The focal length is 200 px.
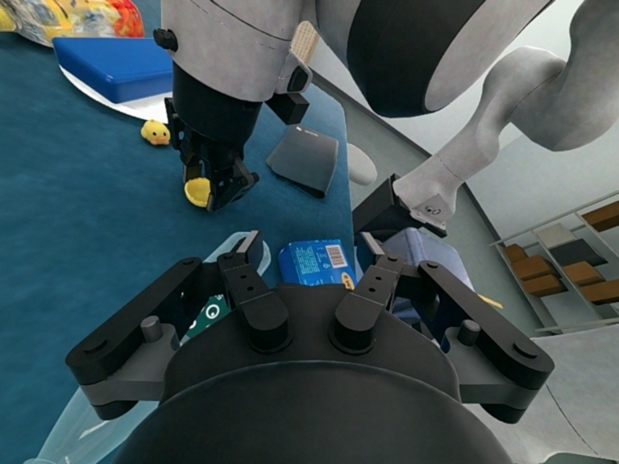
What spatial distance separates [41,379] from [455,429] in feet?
0.903

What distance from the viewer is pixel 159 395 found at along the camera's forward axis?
6.0cm

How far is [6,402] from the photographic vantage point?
146mm

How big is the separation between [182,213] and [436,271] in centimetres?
30.1

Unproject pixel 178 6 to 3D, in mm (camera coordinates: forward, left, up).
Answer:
(123, 78, 135)

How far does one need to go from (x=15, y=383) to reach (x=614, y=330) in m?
0.534

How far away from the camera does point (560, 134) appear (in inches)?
15.10

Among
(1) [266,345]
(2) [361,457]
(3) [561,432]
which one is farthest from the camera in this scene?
(3) [561,432]

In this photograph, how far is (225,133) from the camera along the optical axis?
18.9cm

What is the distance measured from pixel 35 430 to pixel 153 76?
42.2cm

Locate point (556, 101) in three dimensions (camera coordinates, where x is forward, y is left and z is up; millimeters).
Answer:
(371, -448, 236)

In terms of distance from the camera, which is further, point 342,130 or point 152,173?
point 342,130

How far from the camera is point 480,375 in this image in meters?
0.061

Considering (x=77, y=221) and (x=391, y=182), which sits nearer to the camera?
(x=77, y=221)

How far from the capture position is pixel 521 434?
0.236 metres

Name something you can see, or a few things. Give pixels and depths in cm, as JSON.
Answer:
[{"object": "yellow rubber duck", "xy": [157, 137], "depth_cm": 30.4}]

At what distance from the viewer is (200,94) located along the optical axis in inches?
6.34

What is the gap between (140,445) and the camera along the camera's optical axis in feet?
0.087
